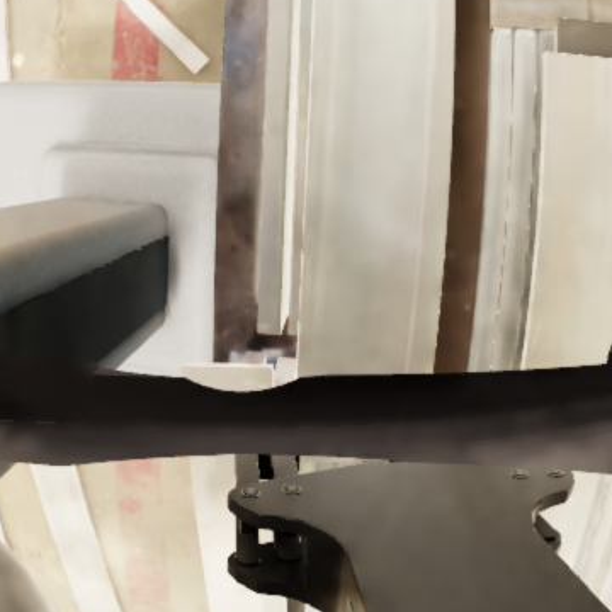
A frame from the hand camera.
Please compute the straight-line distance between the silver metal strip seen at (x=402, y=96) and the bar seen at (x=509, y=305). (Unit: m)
My estimate is 0.108 m.
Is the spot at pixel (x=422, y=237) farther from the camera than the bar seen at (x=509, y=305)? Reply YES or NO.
NO
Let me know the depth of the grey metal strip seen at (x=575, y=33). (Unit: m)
I'd estimate 0.199 m.
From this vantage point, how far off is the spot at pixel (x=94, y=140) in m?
0.746 m or so.
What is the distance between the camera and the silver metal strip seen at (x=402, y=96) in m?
Depth: 0.177 m.
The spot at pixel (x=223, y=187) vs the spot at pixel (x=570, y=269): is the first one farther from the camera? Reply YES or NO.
YES
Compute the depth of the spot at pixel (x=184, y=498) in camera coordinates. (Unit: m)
1.233 m, roughly.
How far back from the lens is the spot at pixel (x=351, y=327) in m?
It's about 0.196 m away.
